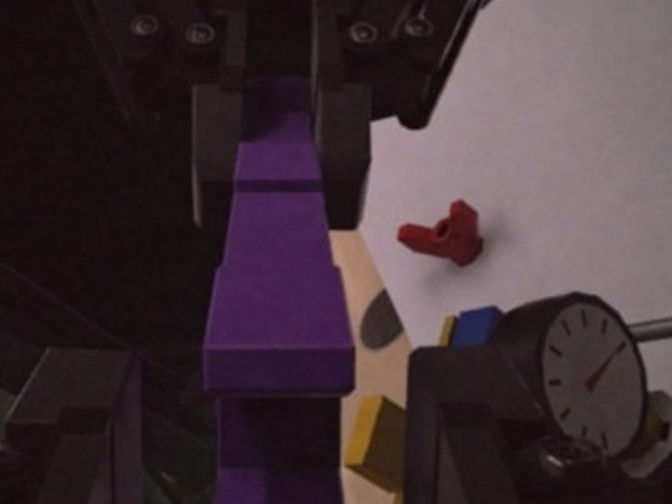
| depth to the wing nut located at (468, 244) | 65.8 cm |
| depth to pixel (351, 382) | 9.5 cm |
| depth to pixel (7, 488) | 7.9 cm |
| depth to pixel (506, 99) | 72.4 cm |
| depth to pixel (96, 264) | 203.6 cm |
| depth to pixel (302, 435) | 11.6 cm |
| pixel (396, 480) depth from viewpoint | 38.2 cm |
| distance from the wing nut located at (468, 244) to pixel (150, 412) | 123.8 cm |
